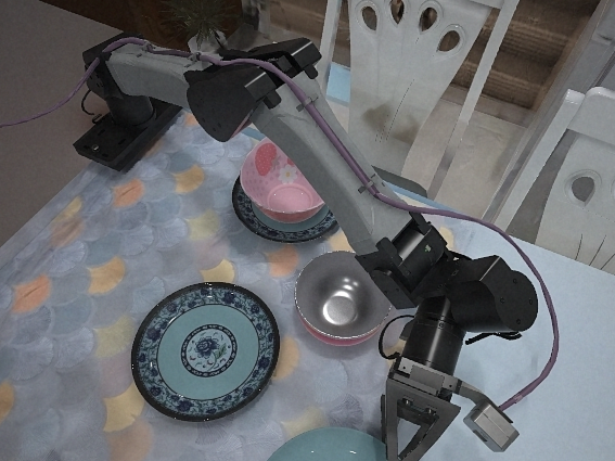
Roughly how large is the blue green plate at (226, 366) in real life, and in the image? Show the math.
Real span ~ 18.0 cm
Edges: (131, 351), (279, 351)
Span in pixels = 279 - 131 = 148 px
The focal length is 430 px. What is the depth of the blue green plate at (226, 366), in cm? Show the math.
Distance = focal length * real span / span in pixels = 430 * 18.0 / 148 = 52.3 cm
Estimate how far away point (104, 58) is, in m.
0.556
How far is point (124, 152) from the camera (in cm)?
66.6
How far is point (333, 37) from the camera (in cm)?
98.8
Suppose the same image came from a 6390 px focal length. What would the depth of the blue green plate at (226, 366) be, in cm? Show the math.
Distance = focal length * real span / span in pixels = 6390 * 18.0 / 148 = 777.2 cm
